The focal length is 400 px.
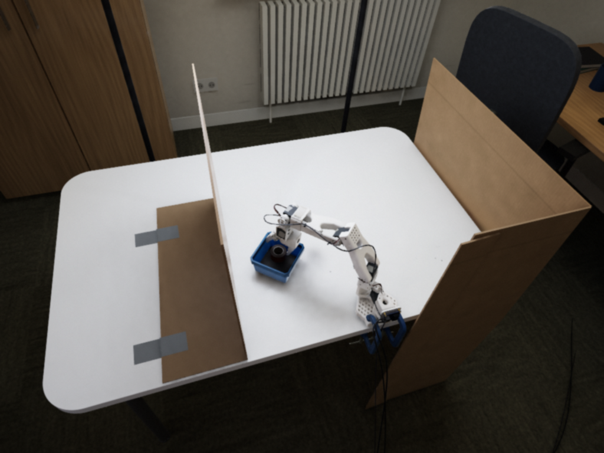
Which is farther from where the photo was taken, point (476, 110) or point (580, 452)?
point (580, 452)

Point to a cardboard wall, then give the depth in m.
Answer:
[492,166], 1.095 m

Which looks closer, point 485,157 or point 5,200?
point 485,157

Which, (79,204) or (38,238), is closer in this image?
(79,204)

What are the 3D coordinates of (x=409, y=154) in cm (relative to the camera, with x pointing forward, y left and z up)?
(143.7, -38.8, 25.8)

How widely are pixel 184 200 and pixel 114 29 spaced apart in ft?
1.748

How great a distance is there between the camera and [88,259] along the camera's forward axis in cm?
107.2

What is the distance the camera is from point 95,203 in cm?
120.1

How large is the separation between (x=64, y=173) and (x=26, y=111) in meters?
0.380

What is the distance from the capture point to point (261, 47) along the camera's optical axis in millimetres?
2354

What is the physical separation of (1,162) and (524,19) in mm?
2337

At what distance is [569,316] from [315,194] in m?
1.470

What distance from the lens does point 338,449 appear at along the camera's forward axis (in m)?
1.471

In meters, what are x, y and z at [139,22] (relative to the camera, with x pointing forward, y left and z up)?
(1.675, 0.683, 0.856)

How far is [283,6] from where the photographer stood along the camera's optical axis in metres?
2.165

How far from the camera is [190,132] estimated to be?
8.649ft

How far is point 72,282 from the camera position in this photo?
102.3 centimetres

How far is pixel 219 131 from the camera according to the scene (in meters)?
2.657

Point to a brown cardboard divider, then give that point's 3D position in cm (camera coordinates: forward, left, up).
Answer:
[209, 306], at (99.7, 23.1, -20.0)
